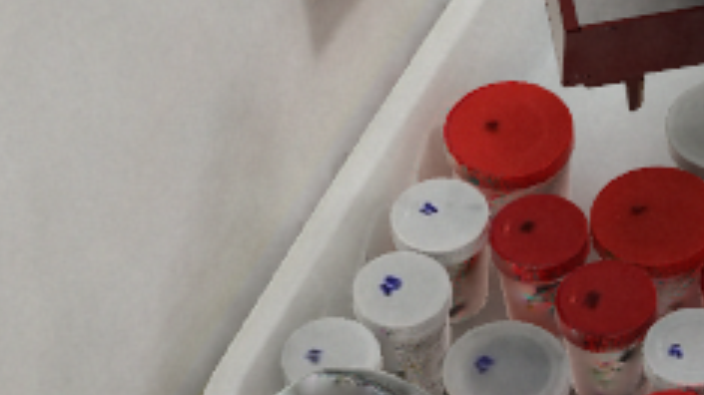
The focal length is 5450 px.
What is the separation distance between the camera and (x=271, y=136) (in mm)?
2284

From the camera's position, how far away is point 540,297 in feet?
7.567

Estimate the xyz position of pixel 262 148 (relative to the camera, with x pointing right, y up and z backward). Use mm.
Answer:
(-38, 21, -2279)

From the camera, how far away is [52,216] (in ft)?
6.949

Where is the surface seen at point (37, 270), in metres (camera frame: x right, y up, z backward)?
(-0.122, -0.029, -2.120)

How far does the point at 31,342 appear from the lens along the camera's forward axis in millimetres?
2133

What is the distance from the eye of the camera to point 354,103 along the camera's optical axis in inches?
92.70

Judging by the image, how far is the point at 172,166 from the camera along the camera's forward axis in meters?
2.204

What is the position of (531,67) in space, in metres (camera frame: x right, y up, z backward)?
(0.080, 0.058, -2.426)

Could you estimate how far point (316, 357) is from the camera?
7.443ft

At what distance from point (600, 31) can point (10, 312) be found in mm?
262

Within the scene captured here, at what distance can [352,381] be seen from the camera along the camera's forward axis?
6.620 ft

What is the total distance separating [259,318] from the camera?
7.450 feet
